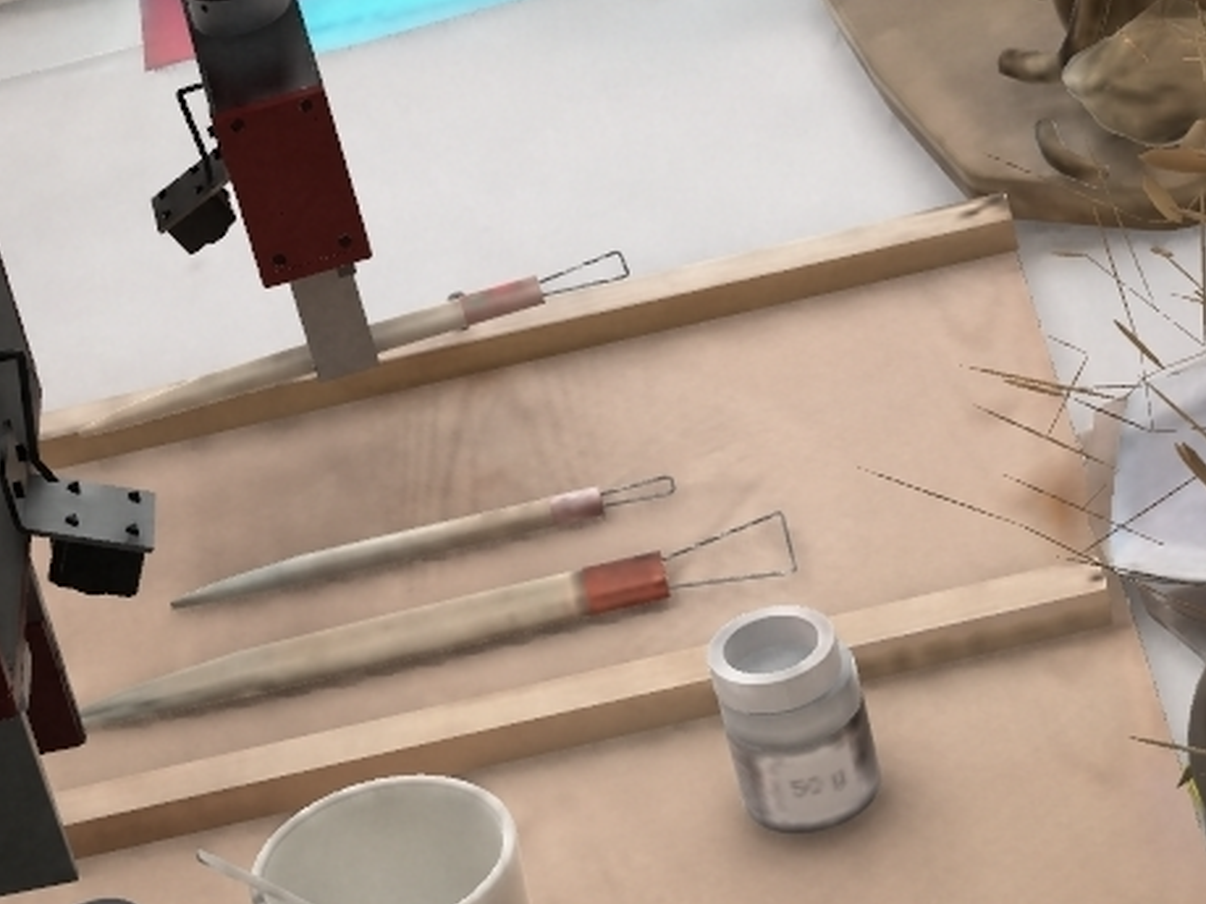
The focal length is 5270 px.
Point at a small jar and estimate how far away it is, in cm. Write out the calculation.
Location: (808, 790)
Edge pixels: (739, 784), (877, 757)
Apparent size = sqrt((877 - 739)^2 + (784 - 757)^2) = 141 px
True size ≈ 4.9 cm
Distance from the camera = focal length * true size / apparent size = 5270 * 4.9 / 141 = 183.1 cm
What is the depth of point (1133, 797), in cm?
180.7
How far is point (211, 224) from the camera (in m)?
2.019
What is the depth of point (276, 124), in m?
1.924
